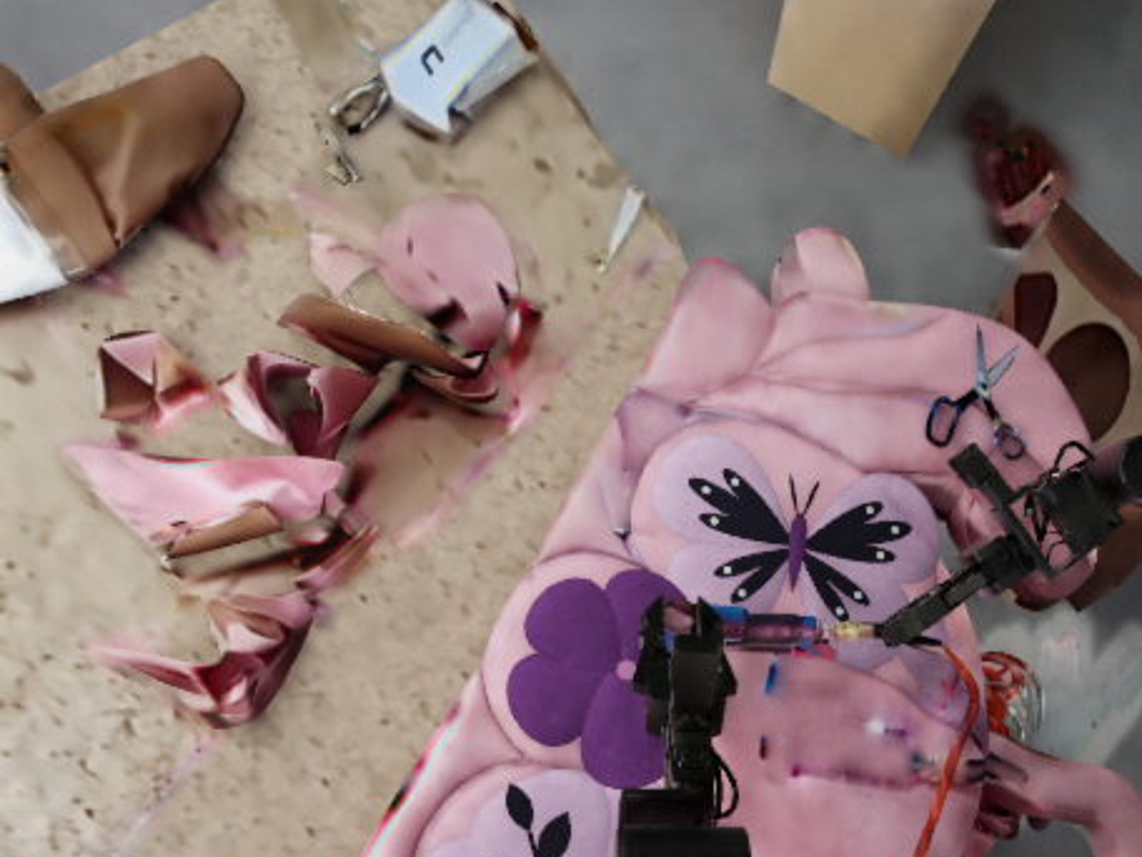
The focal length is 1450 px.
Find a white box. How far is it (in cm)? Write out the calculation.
Position in the image: (462, 38)
Edges: (422, 22), (485, 95)
Span in the image = √((485 − 422)² + (95 − 22)²) = 96 px
True span ≈ 13.3 cm
Distance from the camera = focal length × true span / span in the image = 1450 × 13.3 / 96 = 200.9 cm
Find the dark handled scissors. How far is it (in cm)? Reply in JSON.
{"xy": [965, 399], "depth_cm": 192.4}
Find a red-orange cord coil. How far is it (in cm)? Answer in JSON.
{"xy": [997, 705], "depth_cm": 284.3}
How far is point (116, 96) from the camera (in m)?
1.92
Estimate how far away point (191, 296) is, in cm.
190.9
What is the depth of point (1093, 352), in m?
3.01
